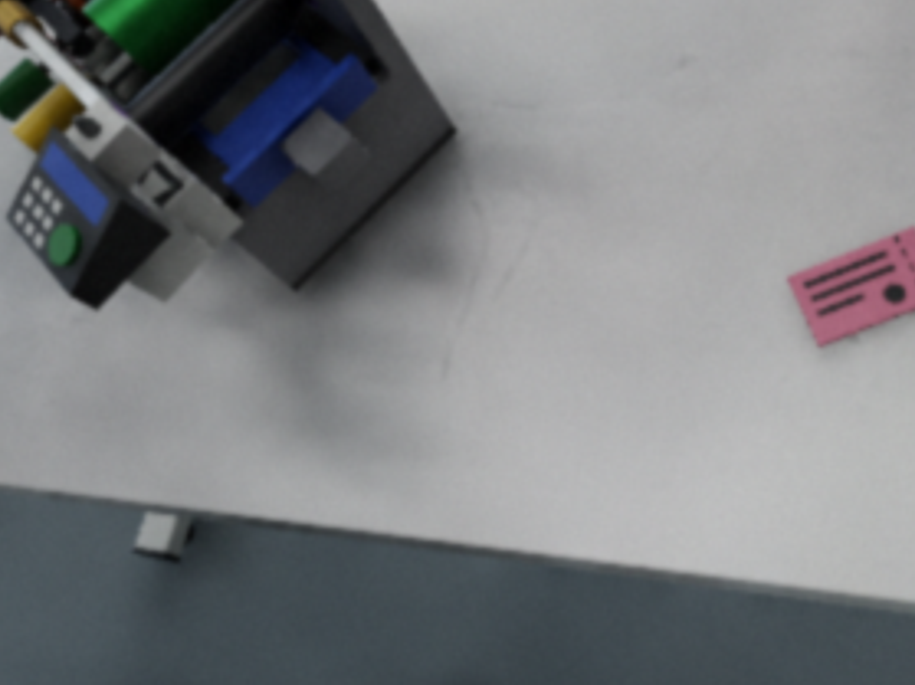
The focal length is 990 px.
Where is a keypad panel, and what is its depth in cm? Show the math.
Position in the image: (149, 247)
Opposite edges: (45, 139), (173, 292)
Apparent span = √((173 − 45)² + (292 − 139)²) = 199 px
Physical span ≈ 7.5 cm
Depth = focal length × physical span ÷ apparent span = 990 × 7.5 ÷ 199 = 37.3 cm
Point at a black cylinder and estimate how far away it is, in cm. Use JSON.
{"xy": [227, 67], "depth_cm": 42.4}
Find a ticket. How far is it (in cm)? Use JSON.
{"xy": [837, 293], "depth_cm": 40.6}
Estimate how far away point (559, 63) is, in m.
0.495
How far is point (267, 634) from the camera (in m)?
1.233
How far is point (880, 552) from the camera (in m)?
0.365
